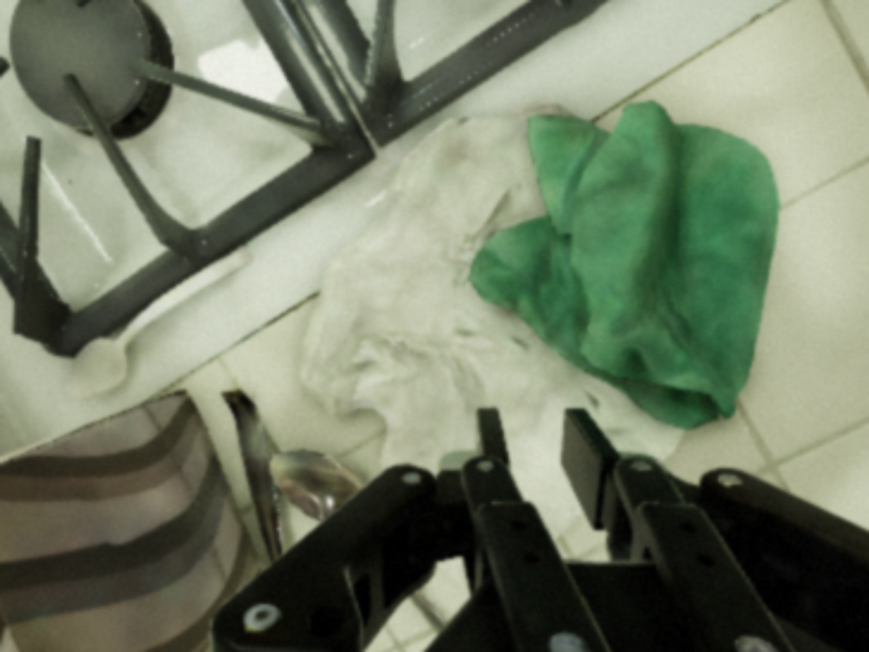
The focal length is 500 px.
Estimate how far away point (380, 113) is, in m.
0.243
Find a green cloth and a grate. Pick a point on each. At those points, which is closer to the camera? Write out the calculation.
Green cloth: pixel (605, 263), depth ≈ 19.6 cm
Grate: pixel (344, 151), depth ≈ 24.9 cm
Depths: 19.6 < 24.9
Closer: green cloth
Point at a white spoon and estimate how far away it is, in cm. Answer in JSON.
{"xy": [103, 376], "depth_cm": 29.5}
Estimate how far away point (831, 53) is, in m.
0.221
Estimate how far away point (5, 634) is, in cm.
15.1
